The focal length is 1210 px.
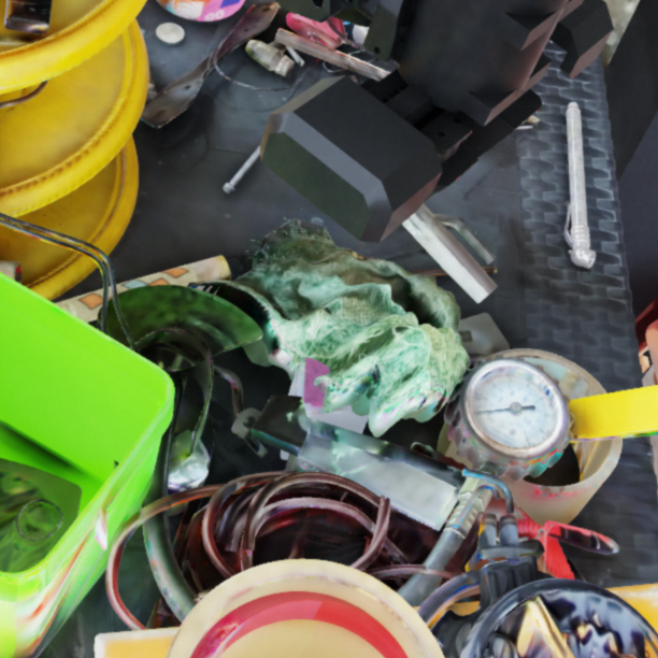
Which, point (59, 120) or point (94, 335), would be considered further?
point (59, 120)

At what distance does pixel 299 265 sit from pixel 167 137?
14.2 cm

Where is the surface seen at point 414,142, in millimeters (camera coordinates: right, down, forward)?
(32, -71, 455)

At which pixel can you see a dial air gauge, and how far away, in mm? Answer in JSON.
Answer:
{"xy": [529, 435], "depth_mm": 589}

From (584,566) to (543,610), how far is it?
0.187m

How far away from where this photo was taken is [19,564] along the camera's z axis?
0.543 m

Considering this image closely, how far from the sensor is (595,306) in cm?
73.2

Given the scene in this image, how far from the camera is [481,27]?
44.8 cm

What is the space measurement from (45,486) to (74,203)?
0.644ft

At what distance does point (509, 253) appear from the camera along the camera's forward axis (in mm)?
748

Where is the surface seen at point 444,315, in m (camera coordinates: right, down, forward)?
(0.063, -0.007, 0.655)

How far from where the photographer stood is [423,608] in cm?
47.0

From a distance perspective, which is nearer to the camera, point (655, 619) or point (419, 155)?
point (419, 155)

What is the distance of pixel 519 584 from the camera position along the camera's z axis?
1.558 feet

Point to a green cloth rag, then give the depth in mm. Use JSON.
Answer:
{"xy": [348, 309], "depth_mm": 631}

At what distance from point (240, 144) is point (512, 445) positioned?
0.937ft

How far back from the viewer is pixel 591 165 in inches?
31.56

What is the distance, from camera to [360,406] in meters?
0.587

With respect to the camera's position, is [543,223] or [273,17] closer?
[543,223]
